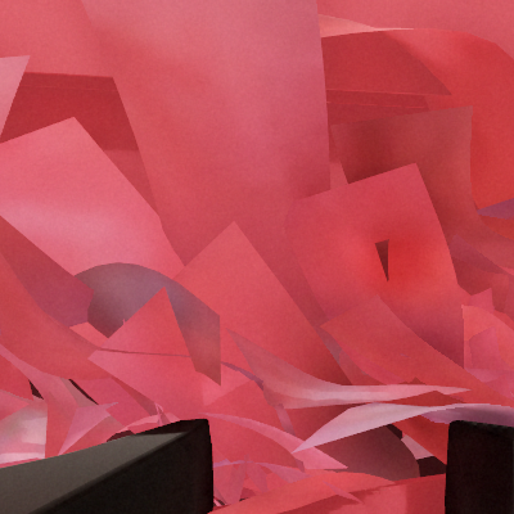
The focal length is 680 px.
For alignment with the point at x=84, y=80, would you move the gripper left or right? left
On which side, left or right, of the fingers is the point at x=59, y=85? left
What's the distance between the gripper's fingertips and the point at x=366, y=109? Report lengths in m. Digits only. 0.046
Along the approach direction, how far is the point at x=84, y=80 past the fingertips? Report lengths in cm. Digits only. 0.7
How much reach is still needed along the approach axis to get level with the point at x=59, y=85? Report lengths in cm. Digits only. 0.7
